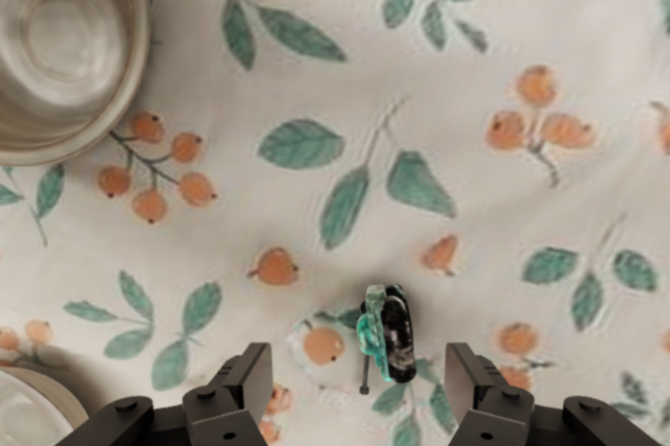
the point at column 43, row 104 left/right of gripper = left
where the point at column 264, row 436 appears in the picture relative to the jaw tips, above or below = below
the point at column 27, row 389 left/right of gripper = left
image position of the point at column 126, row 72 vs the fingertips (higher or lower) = higher
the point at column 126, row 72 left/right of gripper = left
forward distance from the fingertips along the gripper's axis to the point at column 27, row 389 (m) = 0.05
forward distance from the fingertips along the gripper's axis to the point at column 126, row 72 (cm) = 5
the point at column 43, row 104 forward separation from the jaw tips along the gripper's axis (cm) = 9
